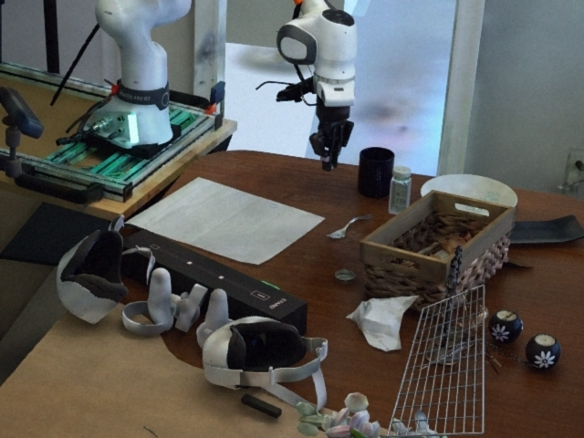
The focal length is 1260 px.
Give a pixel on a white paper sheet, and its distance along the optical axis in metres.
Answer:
(208, 219), 2.794 metres

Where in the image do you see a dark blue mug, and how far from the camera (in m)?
(381, 167), 2.883 m

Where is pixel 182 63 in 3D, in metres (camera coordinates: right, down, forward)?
(-0.396, -0.565, 4.587)

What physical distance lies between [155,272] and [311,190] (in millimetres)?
699

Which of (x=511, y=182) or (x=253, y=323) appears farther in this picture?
(x=511, y=182)

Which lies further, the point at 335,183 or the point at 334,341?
the point at 335,183

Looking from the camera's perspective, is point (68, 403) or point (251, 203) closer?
point (68, 403)

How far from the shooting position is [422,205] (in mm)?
2654

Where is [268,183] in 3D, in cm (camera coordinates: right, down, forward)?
(-5.5, -8.3, 297.1)

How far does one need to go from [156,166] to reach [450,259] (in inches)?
36.75

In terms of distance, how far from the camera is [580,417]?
2.19 metres

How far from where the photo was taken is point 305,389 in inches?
88.01

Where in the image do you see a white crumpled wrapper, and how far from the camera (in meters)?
(380,326), 2.382 meters

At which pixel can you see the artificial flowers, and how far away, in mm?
(362,426), 1969 mm

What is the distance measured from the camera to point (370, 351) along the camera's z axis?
234.9 centimetres

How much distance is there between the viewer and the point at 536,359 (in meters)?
2.29

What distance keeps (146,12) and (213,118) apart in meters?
0.46

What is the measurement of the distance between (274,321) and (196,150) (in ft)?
3.44

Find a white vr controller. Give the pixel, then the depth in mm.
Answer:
(160, 277), 2334 mm

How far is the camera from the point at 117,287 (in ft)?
7.61

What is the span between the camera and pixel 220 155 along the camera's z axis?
3.10 m

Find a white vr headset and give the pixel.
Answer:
(95,290)

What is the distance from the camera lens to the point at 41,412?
84.45 inches
